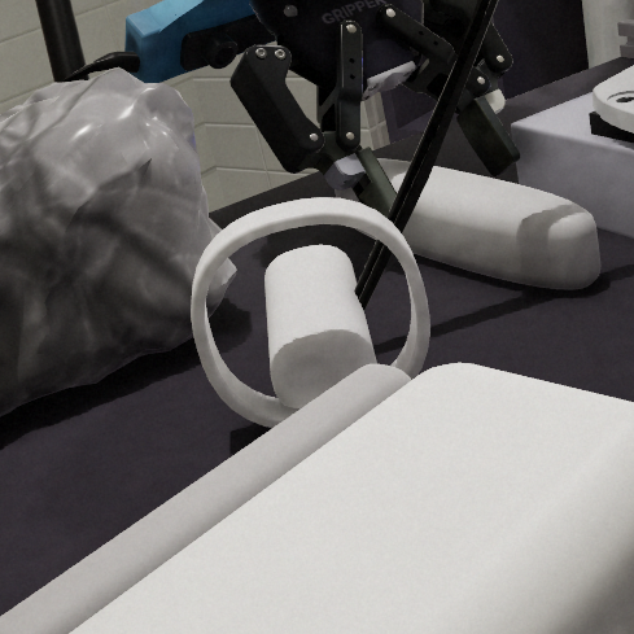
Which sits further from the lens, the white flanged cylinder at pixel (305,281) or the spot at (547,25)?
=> The spot at (547,25).
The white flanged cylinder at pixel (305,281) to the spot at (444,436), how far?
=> 20.7 cm.
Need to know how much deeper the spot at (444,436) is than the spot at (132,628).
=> 4.3 cm.
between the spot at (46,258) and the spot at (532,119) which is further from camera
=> The spot at (532,119).
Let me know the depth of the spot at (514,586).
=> 24.7 cm.
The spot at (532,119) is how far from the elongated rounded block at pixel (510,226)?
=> 10.8 cm.
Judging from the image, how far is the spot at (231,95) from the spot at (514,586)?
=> 157.2 cm.
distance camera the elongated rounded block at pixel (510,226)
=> 51.0 cm.
